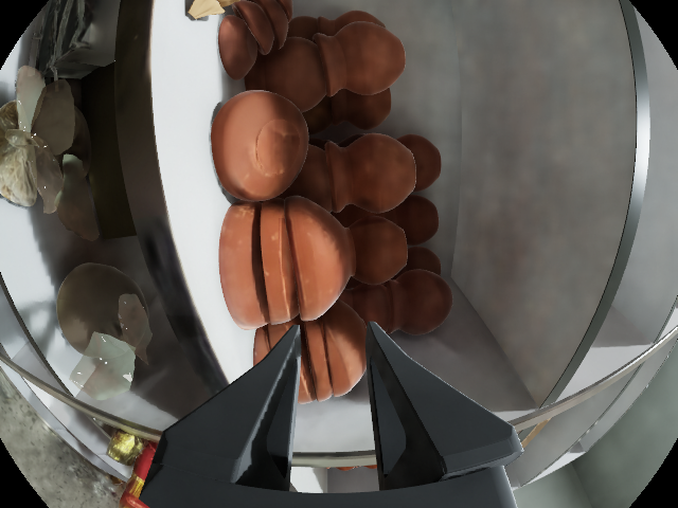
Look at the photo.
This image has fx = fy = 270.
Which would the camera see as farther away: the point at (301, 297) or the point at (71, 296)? the point at (71, 296)
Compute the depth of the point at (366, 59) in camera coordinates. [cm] 20.0 centimetres
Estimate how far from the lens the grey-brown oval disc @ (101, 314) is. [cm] 22.7 centimetres
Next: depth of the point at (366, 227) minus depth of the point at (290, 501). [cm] 26.4 centimetres
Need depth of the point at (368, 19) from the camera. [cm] 23.9 centimetres
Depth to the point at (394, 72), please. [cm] 21.8 centimetres
